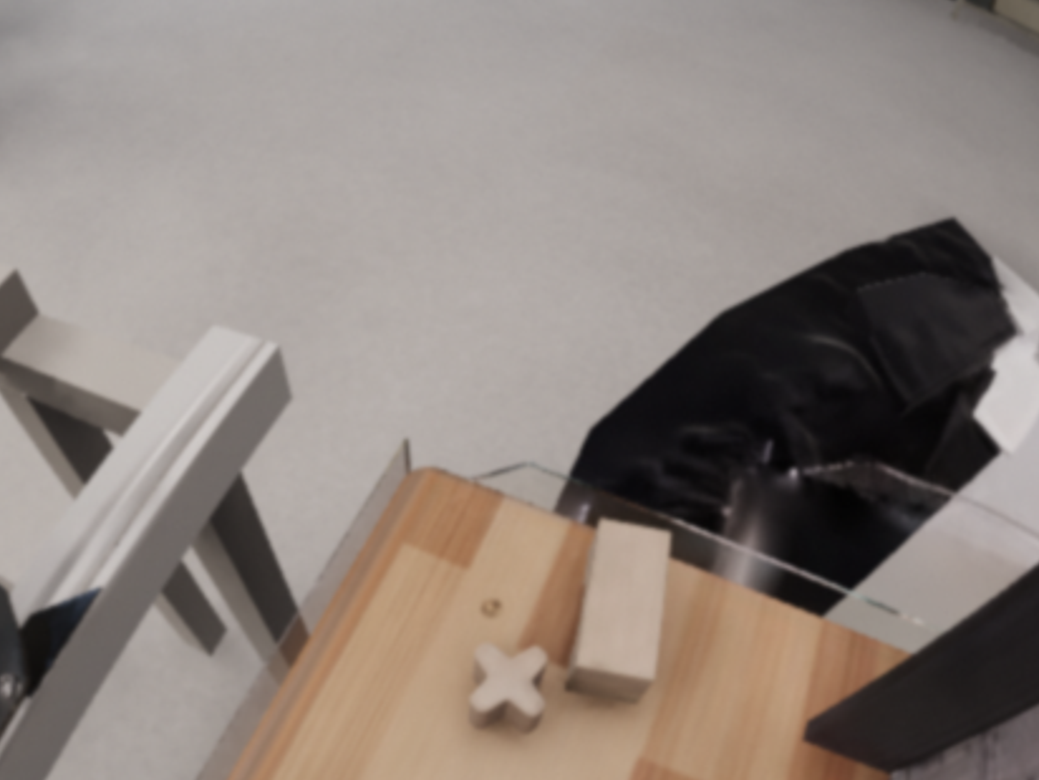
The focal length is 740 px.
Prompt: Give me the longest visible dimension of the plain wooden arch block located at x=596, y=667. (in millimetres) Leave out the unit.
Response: 66

